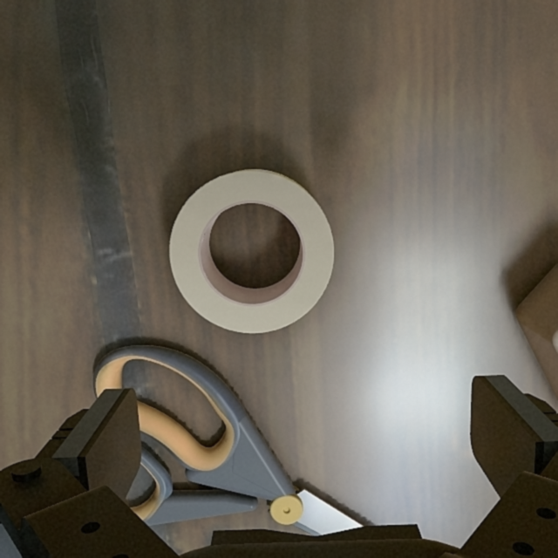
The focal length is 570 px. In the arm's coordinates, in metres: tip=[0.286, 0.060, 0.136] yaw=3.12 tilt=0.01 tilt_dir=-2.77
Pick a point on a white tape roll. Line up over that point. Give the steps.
White tape roll: at (264, 305)
Spot straight below the gripper: (293, 309)
Error right in the image ≈ -0.011 m
Error up in the image ≈ 0.010 m
Image right, in the arm's axes = (cos(yaw), sin(yaw)) = (cos(3.12), sin(3.12)) = (-1.000, 0.022)
Image up, in the arm's axes = (-sin(yaw), cos(yaw)) = (-0.022, -1.000)
Move = error right × image right + error up × image up = -0.011 × (-1.000, 0.022) + 0.010 × (-0.022, -1.000) = (0.011, -0.010) m
Goal = tip + move = (0.286, 0.060) + (0.011, -0.010) = (0.297, 0.050) m
Length of the move = √(0.011² + (-0.010)²) = 0.015 m
Lined up already (within 0.02 m)? 0.015 < 0.02, so yes
